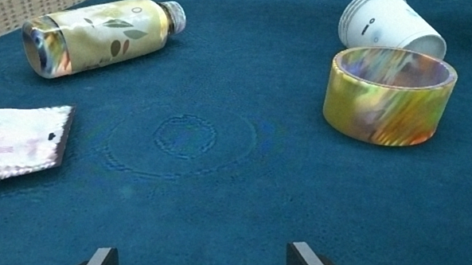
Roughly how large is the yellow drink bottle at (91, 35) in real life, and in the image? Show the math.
Real span ≈ 17.1 cm
Edge pixels: (25, 52), (170, 16)
Apparent span = √((170 - 25)² + (52 - 16)²) = 149 px
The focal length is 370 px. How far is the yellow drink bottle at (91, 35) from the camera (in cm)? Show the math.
Depth = focal length · real span / apparent span = 370 · 17.1 / 149 = 42.5 cm
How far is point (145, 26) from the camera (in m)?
0.425
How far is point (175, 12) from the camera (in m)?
0.459
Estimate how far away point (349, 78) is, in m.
0.280
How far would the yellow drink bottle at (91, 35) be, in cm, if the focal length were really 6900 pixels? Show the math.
Depth = focal length · real span / apparent span = 6900 · 17.1 / 149 = 791.9 cm
